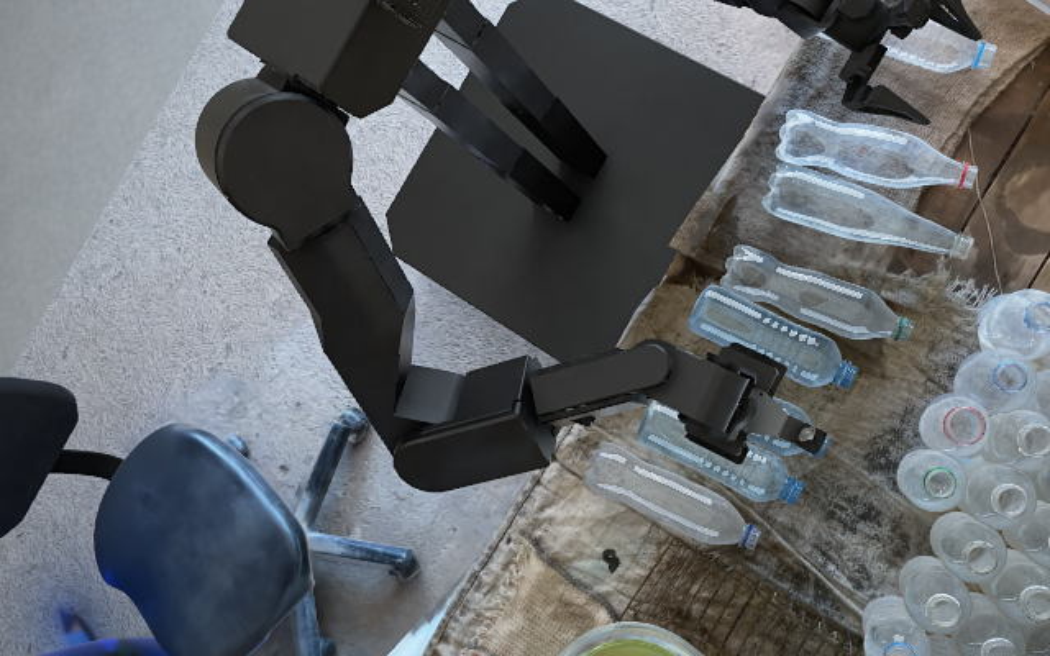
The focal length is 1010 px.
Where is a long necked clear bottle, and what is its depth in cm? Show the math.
Location: (834, 199)
Edges: (767, 184), (969, 251)
Size in pixels = √((969 − 767)² + (251 − 184)²) = 213 px
True size ≈ 23.7 cm
Distance = focal length × true size / size in pixels = 1010 × 23.7 / 213 = 112.4 cm
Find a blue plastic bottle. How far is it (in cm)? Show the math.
Location: (816, 361)
Edges: (695, 303), (853, 378)
Size in pixels = √((853 − 695)² + (378 − 303)²) = 175 px
True size ≈ 19.9 cm
Distance = focal length × true size / size in pixels = 1010 × 19.9 / 175 = 114.9 cm
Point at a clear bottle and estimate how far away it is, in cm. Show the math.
Location: (906, 164)
Edges: (779, 130), (974, 179)
Size in pixels = √((974 − 779)² + (179 − 130)²) = 201 px
True size ≈ 22.4 cm
Distance = focal length × true size / size in pixels = 1010 × 22.4 / 201 = 112.6 cm
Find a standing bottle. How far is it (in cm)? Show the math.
Location: (960, 533)
Edges: (952, 573), (981, 523)
Size in pixels = √((981 − 952)² + (573 − 523)²) = 58 px
True size ≈ 5.8 cm
Distance = focal length × true size / size in pixels = 1010 × 5.8 / 58 = 101.0 cm
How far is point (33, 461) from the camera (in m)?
1.766
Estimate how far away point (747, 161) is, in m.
1.267
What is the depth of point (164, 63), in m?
2.549
